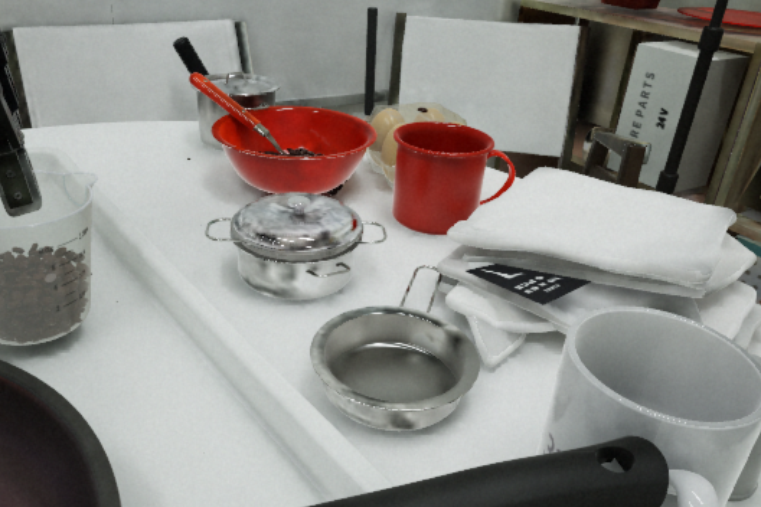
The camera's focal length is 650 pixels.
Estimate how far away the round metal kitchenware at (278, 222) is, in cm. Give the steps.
Physical size ≈ 9.6 cm
Opposite edges: (233, 222), (361, 222)
Size in the image = 361 − 233 = 128 px
Depth = focal length × physical size ÷ size in the image = 650 × 9.6 ÷ 128 = 48.8 cm
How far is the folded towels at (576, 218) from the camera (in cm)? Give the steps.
Physical size ≈ 16.5 cm
Opposite edges: (487, 202), (720, 246)
Size in the image = √((720 − 487)² + (246 − 202)²) = 237 px
Depth = focal length × physical size ÷ size in the image = 650 × 16.5 ÷ 237 = 45.3 cm
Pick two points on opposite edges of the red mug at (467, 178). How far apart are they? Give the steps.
Physical size ≈ 11.3 cm
Opposite edges: (394, 177), (514, 180)
Size in the image = √((514 − 394)² + (180 − 177)²) = 120 px
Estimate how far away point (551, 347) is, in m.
0.447
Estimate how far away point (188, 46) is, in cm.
115.6
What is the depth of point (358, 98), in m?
1.593
